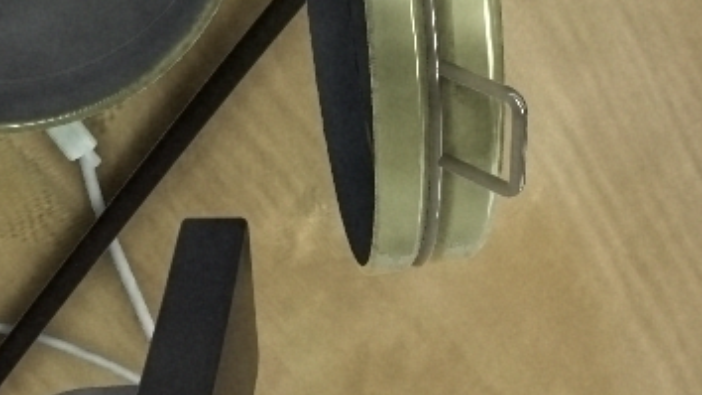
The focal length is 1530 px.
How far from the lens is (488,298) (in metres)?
0.550

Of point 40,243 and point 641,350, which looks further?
point 641,350

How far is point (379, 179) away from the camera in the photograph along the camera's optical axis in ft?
0.691

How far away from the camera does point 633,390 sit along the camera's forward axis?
59.1cm

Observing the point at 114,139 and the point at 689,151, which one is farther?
the point at 689,151

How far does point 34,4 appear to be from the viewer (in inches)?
13.54

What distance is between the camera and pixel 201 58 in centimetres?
47.4

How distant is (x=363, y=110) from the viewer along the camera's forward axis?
0.284m

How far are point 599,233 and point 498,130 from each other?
345 mm

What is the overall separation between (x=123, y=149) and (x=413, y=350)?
0.136 meters

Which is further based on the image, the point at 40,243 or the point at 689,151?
the point at 689,151

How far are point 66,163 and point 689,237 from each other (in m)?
0.227

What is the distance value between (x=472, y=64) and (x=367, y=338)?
1.150ft

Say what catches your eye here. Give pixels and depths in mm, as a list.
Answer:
- black power cable (229, 78): 460 mm

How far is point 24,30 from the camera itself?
1.094ft

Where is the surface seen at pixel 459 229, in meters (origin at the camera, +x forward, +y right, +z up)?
(0.223, 0.016, -0.005)

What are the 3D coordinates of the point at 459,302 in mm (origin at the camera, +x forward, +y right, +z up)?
(548, 39, -38)

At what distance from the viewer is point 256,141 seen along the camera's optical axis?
49.4cm
